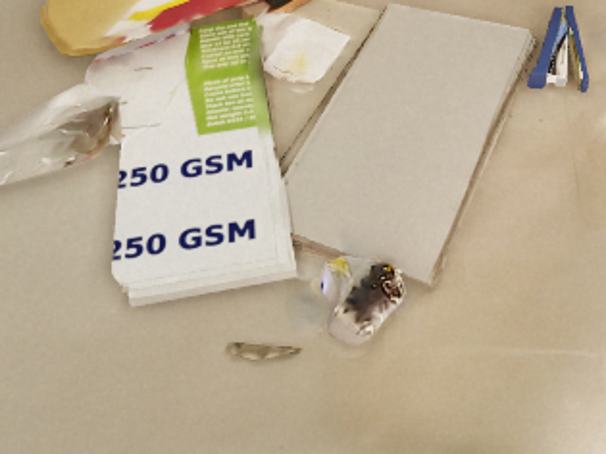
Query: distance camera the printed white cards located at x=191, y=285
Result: about 870 mm
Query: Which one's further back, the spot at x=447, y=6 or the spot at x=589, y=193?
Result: the spot at x=447, y=6
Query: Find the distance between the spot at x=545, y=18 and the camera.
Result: about 1061 mm
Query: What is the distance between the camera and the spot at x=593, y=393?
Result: about 788 mm
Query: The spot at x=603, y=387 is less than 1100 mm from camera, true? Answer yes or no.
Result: yes
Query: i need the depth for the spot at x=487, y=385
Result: about 801 mm
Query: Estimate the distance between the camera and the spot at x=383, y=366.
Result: about 820 mm
